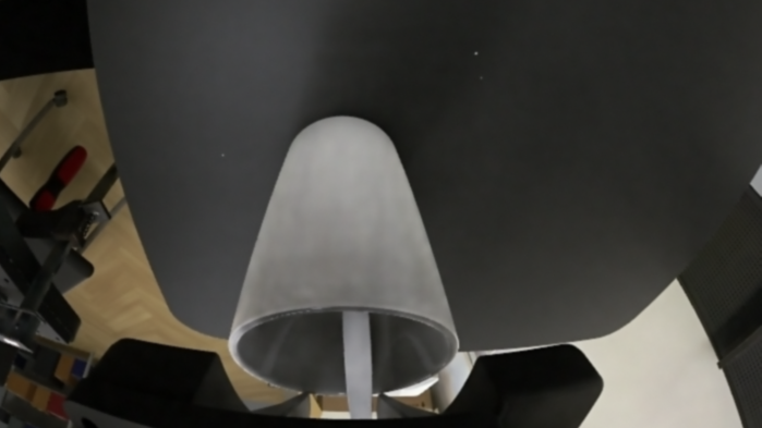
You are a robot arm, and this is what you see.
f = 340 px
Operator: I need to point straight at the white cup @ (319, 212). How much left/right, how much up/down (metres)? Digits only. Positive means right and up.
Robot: -0.008, 0.089
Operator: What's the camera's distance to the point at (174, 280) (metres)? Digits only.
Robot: 0.297
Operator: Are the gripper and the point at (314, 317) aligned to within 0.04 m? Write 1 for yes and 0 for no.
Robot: 1
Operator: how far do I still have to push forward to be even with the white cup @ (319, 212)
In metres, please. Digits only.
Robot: 0.009
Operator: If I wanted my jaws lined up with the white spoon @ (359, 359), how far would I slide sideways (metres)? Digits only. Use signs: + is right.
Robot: 0.007
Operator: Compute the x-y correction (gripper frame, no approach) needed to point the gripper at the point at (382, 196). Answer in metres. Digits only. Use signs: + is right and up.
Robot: 0.015, 0.091
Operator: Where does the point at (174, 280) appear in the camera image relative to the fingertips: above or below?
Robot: above
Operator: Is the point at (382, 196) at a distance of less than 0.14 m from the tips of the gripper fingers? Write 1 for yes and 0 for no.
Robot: 1
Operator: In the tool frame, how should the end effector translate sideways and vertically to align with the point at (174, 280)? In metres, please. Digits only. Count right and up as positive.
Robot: -0.163, -0.033
